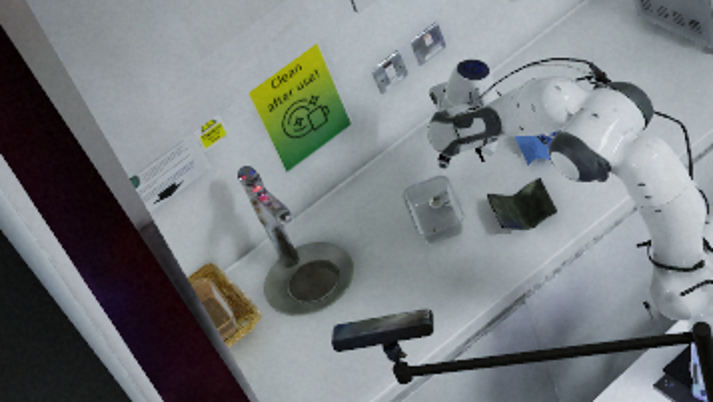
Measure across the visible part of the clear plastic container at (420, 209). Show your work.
Actual size ≈ 11.8 cm
Edge pixels: (411, 219), (459, 201)
Size in pixels = √((459 - 411)² + (219 - 201)²) = 51 px
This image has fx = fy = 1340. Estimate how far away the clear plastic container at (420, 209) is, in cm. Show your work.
Distance = focal length · actual size / size in pixels = 1340 · 11.8 / 51 = 310.0 cm
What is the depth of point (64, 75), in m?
2.096
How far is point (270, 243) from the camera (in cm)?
327.6
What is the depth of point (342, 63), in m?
3.162
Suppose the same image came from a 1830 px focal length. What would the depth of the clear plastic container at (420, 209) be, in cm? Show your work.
Distance = focal length · actual size / size in pixels = 1830 · 11.8 / 51 = 423.4 cm
